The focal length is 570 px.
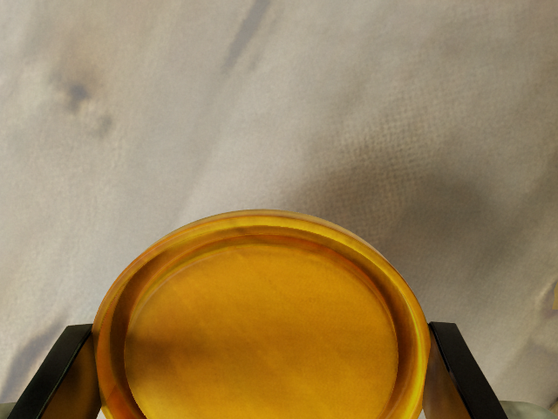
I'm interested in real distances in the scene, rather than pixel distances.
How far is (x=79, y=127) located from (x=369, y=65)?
0.10m

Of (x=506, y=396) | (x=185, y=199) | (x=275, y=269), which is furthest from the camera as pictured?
(x=506, y=396)

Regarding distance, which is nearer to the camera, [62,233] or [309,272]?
[309,272]

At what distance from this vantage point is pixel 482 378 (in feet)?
0.38

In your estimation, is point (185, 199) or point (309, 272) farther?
point (185, 199)

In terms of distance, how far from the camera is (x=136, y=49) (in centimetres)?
17.6

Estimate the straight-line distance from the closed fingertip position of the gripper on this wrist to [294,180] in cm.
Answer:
5.9

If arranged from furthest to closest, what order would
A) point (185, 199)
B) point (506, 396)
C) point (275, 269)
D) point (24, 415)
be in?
point (506, 396)
point (185, 199)
point (275, 269)
point (24, 415)

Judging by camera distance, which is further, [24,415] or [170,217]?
[170,217]

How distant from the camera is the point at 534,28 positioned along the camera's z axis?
0.563 feet

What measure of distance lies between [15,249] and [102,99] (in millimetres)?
64

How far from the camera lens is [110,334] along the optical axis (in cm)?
13.9

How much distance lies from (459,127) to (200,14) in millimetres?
89

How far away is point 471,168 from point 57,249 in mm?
144

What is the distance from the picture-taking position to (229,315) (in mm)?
131

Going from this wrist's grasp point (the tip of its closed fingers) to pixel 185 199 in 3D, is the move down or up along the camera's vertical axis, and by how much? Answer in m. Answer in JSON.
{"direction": "up", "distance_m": 0.036}

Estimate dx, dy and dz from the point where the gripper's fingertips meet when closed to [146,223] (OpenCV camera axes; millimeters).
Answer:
(-41, -28, 47)

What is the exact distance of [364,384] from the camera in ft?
0.45

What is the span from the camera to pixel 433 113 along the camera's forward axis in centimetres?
18.1

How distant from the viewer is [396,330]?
0.454 feet

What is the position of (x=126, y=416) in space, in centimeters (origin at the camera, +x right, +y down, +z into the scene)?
(-3.8, 5.2, 14.4)

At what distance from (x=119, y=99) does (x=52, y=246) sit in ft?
0.19

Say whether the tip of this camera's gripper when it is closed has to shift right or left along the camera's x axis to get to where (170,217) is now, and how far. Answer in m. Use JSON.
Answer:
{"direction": "left", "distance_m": 0.033}

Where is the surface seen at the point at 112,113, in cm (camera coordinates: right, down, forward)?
(-5.4, -3.1, 18.3)

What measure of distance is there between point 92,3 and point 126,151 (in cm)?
4.6

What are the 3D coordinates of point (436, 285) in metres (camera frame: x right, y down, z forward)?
(0.056, 0.027, 0.202)

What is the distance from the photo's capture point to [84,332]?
0.423ft
